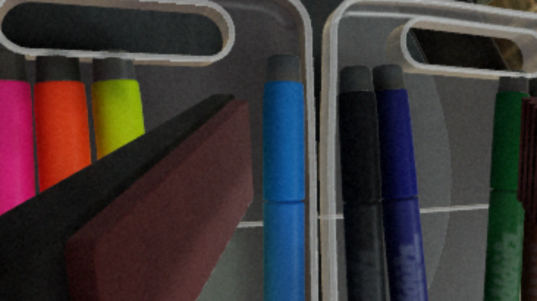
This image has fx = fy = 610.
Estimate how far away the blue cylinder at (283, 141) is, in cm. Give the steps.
Real span ≈ 4.1 cm
Opposite edges: (283, 53), (283, 200)
Apparent span = 200 - 53 = 147 px
Depth = focal length × real span / apparent span = 610 × 4.1 / 147 = 17.0 cm
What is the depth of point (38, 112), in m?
0.144
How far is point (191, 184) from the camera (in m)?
0.084
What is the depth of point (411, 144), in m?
0.183
